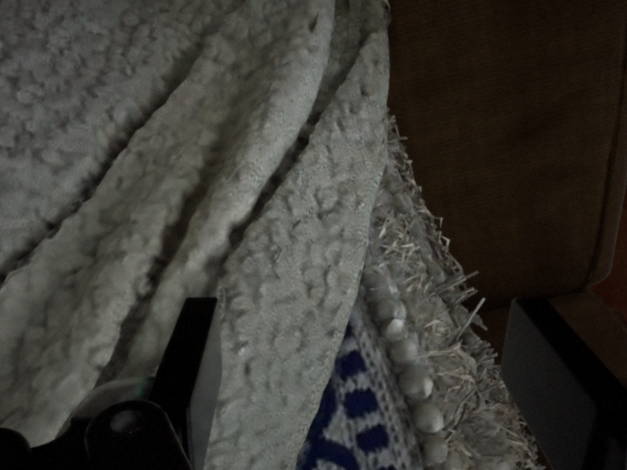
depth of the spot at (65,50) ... 338 millimeters
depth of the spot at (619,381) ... 95 millimeters
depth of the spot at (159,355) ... 263 millimeters
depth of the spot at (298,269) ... 294 millimeters
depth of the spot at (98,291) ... 257 millimeters
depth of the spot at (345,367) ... 324 millimeters
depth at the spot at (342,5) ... 413 millimeters
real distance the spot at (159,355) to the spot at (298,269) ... 83 millimeters
